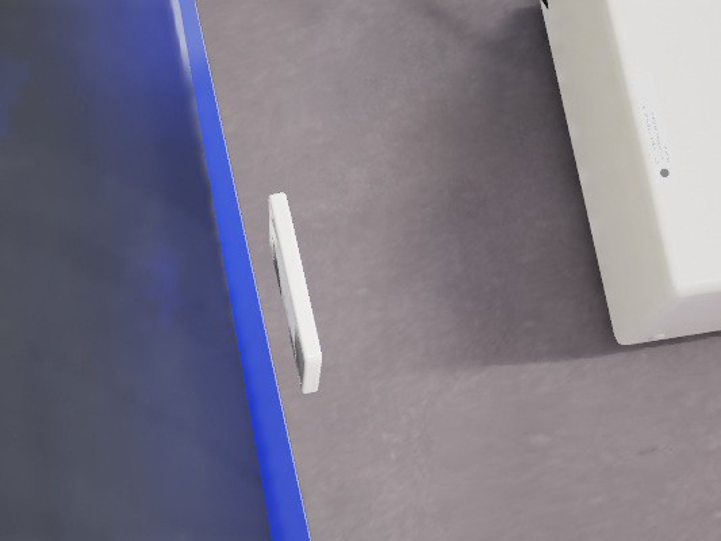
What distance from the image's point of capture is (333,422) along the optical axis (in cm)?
126.1

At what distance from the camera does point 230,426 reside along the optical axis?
200.9 cm

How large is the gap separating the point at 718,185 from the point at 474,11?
1.136 ft

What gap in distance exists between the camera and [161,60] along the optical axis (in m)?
2.141

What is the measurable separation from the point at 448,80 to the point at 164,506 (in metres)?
0.861

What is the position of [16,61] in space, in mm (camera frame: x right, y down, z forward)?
(-488, -297, 2129)

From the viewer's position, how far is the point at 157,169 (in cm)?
209.8

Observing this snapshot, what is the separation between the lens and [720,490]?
126.3cm

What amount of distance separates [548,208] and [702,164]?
223mm

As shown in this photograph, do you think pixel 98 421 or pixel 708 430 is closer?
pixel 708 430

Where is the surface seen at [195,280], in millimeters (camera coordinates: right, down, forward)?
(-227, 14, 2059)

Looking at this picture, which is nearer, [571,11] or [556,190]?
[571,11]

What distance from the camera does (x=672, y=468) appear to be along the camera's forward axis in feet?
4.152

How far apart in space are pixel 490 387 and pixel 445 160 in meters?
0.206

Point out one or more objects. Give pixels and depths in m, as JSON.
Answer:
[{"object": "socket", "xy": [295, 281], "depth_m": 0.720}]

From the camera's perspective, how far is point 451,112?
1339 millimetres

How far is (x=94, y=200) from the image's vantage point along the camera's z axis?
6.828 ft

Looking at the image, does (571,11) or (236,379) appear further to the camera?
(236,379)
